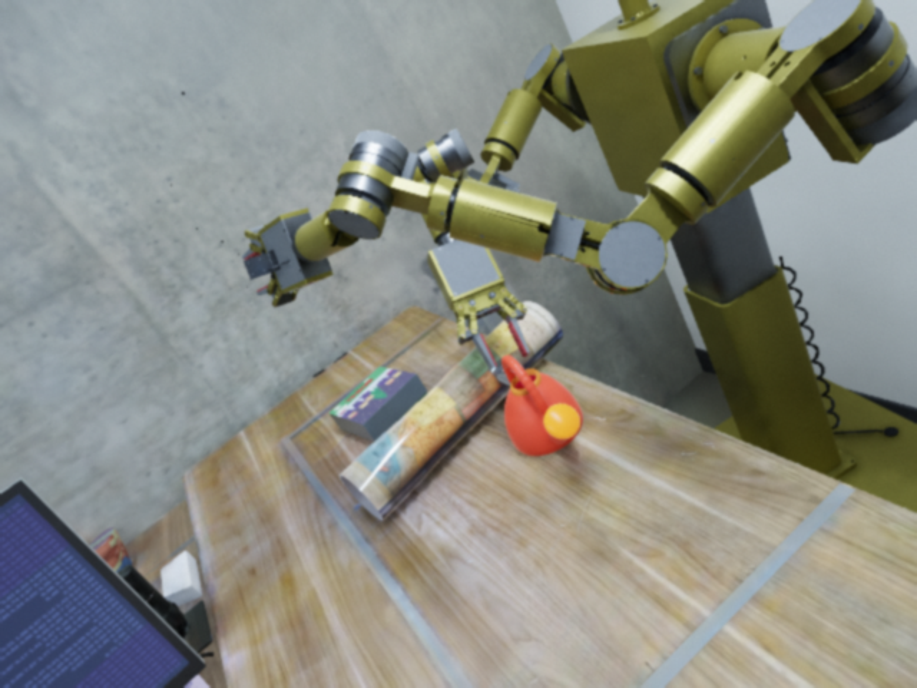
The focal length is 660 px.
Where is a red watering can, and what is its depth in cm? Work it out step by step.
Location: (543, 410)
Edges: (534, 368), (550, 452)
Apparent size = √((550 - 534)² + (452 - 368)²) = 86 px
Actual size ≈ 13.5 cm
Depth = focal length · actual size / apparent size = 660 · 13.5 / 86 = 103.6 cm
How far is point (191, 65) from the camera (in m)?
1.485
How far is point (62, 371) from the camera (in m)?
1.498
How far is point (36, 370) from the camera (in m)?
1.475
